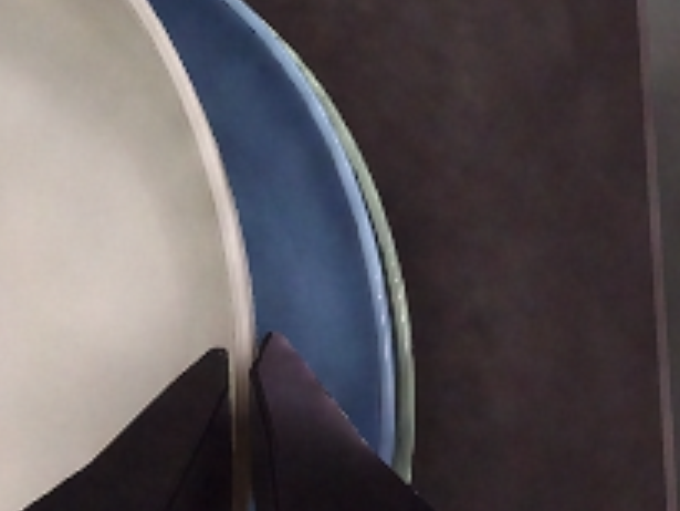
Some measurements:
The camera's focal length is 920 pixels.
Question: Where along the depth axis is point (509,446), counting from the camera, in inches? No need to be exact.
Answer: 7

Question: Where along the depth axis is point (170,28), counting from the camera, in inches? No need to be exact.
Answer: 8

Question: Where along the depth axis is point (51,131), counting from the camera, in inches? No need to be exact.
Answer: 7

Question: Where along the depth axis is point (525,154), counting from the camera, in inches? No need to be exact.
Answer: 7

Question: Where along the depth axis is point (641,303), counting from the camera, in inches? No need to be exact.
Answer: 7

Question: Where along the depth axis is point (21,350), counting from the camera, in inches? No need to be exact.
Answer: 6

